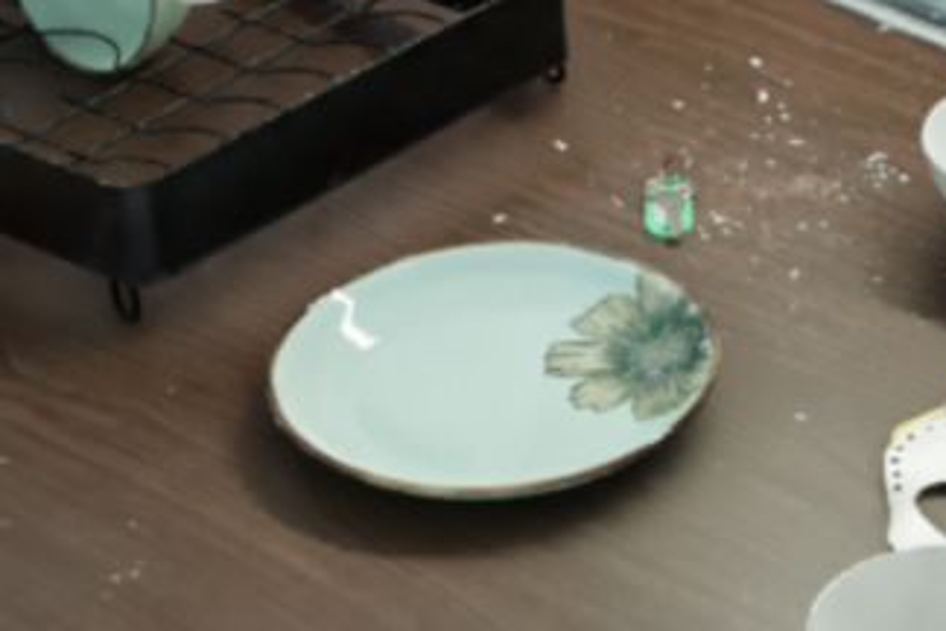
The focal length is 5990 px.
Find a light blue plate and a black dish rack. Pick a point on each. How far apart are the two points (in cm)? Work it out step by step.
Light blue plate: pixel (430, 366), depth ≈ 267.2 cm
Black dish rack: pixel (398, 106), depth ≈ 279.0 cm
Offset in the image plane ≈ 11.9 cm
Depth offset = 279.0 - 267.2 = 11.8 cm
Straight-line distance = √(offset in the image plane² + depth offset²) = √(11.9² + 11.8²) = 16.8 cm
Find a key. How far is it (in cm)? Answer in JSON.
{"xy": [673, 194], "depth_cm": 279.8}
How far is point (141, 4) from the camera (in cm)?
294.6
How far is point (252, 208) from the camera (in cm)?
273.5
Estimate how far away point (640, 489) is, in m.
2.60
